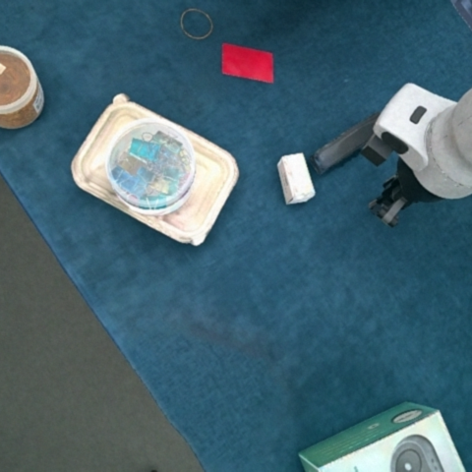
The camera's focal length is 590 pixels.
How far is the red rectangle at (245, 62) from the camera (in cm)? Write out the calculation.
Physical size ≈ 7.2 cm
Opposite edges: (222, 58), (272, 68)
Apparent size = √((272 − 222)² + (68 − 58)²) = 51 px
Distance = focal length × physical size ÷ apparent size = 590 × 7.2 ÷ 51 = 83.3 cm
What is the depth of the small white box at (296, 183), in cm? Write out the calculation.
Physical size ≈ 6.3 cm
Opposite edges: (290, 155), (301, 201)
Apparent size = √((301 − 290)² + (201 − 155)²) = 47 px
Distance = focal length × physical size ÷ apparent size = 590 × 6.3 ÷ 47 = 79.1 cm
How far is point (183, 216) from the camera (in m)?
0.713
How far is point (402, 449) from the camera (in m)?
0.671
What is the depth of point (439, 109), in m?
0.601
